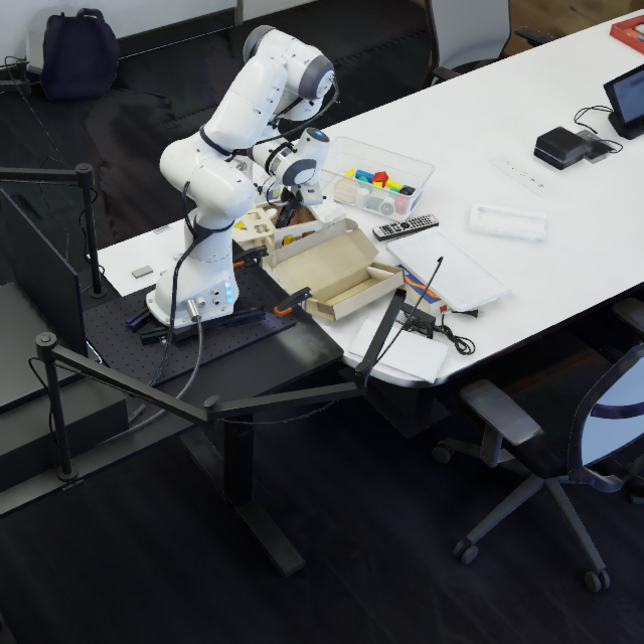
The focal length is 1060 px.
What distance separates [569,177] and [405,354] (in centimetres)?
105.1

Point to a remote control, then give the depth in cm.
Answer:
[394, 228], 311.1 cm

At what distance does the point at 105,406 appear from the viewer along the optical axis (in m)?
2.23

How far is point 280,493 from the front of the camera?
333.9 centimetres

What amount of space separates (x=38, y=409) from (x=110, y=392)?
15.0 centimetres

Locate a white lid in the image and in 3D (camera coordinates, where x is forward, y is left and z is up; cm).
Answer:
(418, 250), at (300.1, -27.1, 20.3)

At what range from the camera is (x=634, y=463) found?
298.1 centimetres

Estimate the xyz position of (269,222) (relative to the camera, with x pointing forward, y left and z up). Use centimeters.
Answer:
(292.2, 14.5, 27.3)

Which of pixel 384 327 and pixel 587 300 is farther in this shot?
pixel 587 300

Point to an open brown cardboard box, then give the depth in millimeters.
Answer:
(341, 258), 2946 millimeters

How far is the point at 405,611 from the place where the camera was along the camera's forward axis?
3049mm

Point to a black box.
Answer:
(559, 149)

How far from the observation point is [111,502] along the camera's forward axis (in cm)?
327.6

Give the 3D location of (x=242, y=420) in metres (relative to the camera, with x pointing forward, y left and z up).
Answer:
(2.933, 0.221, -0.271)

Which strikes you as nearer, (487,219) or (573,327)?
(487,219)

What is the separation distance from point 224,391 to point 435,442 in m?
1.28

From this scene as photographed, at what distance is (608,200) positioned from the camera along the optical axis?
3.32 metres

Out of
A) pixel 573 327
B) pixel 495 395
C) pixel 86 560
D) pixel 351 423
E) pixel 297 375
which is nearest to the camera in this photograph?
pixel 297 375

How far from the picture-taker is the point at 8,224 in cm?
233.4

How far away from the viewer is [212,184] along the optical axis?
2.29m

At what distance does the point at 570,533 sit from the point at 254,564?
3.218ft

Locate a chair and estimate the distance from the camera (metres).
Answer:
(588, 407), 2.652 metres
